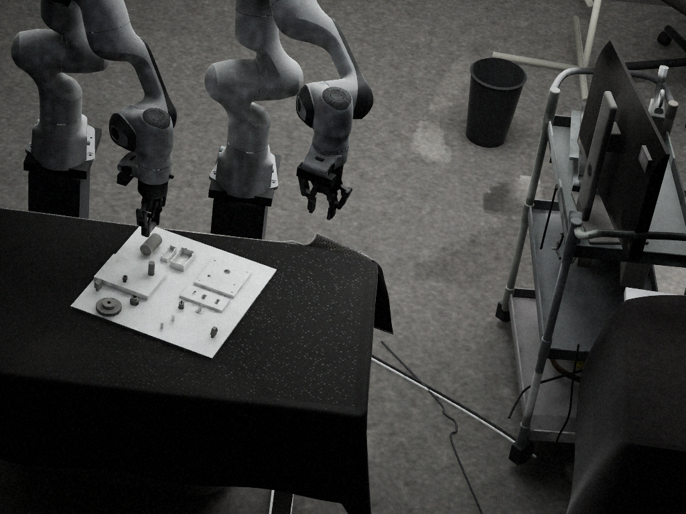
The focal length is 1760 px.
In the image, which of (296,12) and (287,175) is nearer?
(296,12)

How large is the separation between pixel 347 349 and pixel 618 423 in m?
0.69

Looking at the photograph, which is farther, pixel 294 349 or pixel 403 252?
pixel 403 252

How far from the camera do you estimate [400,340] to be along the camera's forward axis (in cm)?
556.1

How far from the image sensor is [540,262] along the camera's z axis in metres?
5.21

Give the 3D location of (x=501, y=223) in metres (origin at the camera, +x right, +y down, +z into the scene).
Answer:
(0.548, -0.117, 6.098)

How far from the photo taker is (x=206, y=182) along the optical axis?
6.09 meters

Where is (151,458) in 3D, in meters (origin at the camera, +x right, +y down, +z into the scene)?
(-0.462, 0.486, 4.239)

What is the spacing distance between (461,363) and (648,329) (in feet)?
3.46

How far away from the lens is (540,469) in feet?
17.02

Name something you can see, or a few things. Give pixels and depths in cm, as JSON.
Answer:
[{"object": "grey disc", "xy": [107, 307], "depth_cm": 429.4}]

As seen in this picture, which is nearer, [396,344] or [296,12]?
[296,12]

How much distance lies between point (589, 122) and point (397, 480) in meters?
1.16

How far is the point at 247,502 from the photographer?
16.259ft

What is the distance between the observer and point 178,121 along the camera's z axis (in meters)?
6.35

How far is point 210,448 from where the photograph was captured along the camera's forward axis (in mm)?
4206

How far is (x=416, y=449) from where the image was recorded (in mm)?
5195

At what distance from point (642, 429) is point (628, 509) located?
0.644ft
